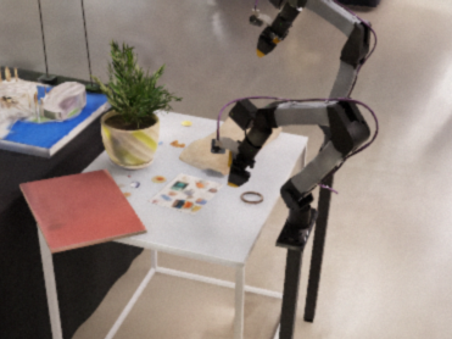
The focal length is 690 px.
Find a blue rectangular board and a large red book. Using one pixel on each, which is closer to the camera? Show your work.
Blue rectangular board: pixel (35, 109), depth ~ 242.9 cm
Large red book: pixel (83, 205), depth ~ 199.4 cm
Compare the depths: 199.4 < 242.9
Closer: large red book
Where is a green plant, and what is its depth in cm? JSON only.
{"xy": [135, 140], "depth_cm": 213.8}
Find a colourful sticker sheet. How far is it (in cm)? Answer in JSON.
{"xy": [195, 194], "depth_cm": 213.0}
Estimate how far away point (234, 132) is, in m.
2.512
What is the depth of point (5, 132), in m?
2.341
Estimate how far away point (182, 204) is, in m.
2.074
